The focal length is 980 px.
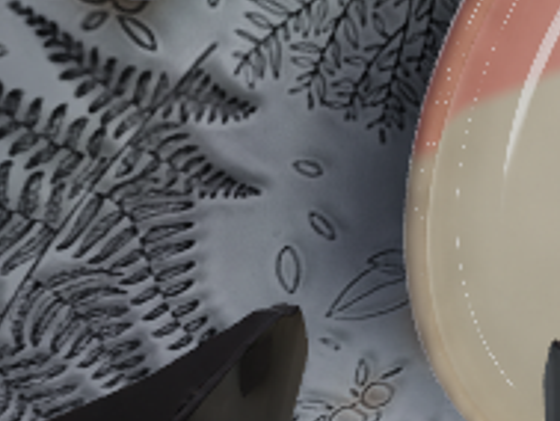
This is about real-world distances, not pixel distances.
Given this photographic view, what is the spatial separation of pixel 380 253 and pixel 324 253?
0.53 inches

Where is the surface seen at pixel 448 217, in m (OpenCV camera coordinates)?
(0.032, 0.001, 0.182)

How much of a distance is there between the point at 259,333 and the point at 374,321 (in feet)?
0.379

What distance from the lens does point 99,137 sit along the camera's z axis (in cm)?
21.1

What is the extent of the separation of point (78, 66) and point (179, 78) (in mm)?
19

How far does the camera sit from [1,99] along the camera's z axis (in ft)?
0.674

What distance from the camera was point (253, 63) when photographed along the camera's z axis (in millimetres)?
206

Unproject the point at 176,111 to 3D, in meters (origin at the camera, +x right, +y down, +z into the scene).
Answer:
(-0.021, -0.020, 0.210)

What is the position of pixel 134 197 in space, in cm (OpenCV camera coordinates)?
(-3.0, -0.3, 21.8)

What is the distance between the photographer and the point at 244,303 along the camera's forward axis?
235 mm

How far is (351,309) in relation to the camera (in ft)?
0.784

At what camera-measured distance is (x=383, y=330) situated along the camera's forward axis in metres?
0.243

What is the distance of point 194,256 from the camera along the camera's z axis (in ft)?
0.745

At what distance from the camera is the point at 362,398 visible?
253 millimetres

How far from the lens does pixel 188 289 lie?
231mm
